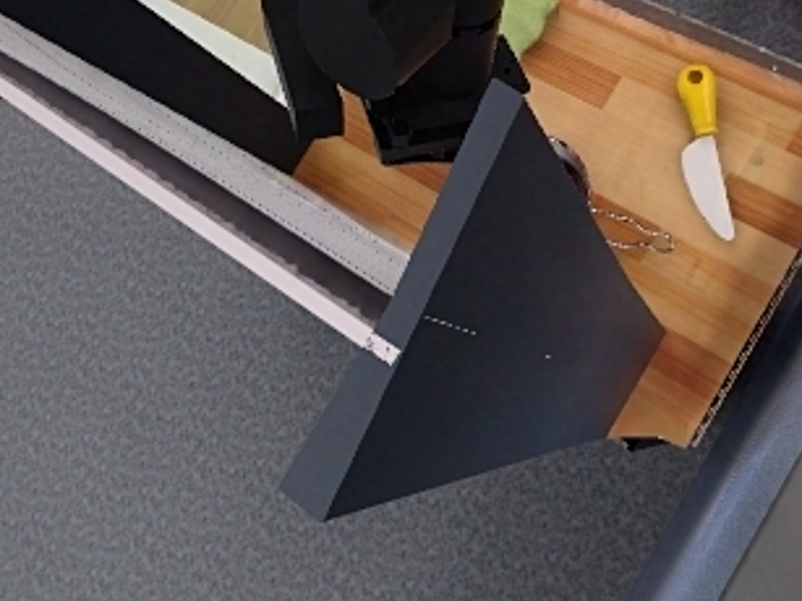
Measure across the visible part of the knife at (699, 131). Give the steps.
Actual size: about 12.0 cm
Edges: (691, 65), (711, 226)
Apparent size = sqrt((711 - 691)^2 + (226 - 65)^2) = 162 px
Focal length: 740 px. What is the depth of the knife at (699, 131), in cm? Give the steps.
Depth = focal length * actual size / apparent size = 740 * 12.0 / 162 = 54.8 cm
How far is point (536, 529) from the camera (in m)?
1.085
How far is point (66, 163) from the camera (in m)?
1.483
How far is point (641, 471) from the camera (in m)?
1.065
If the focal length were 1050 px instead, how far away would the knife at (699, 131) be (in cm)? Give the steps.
Depth = focal length * actual size / apparent size = 1050 * 12.0 / 162 = 77.8 cm
